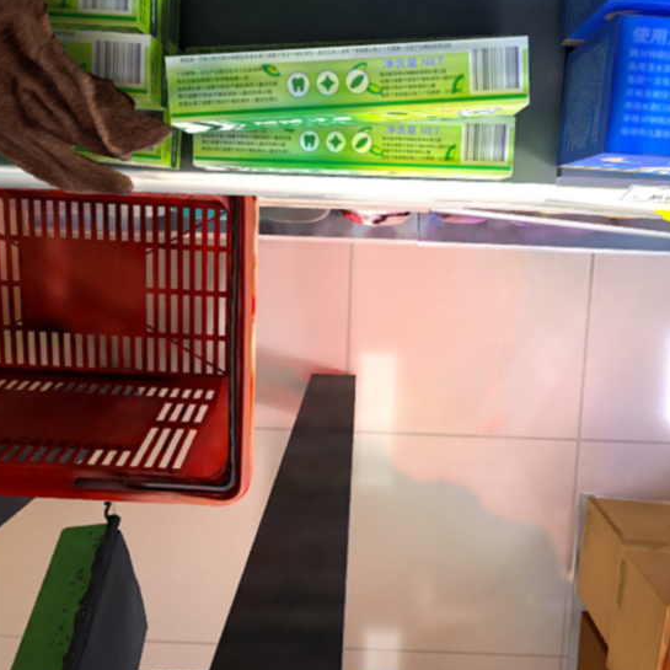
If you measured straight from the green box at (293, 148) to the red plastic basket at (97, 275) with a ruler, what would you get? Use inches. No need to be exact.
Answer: 22 inches.
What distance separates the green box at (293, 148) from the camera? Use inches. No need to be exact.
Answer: 17 inches.
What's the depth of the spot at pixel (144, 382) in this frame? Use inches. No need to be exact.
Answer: 38 inches.
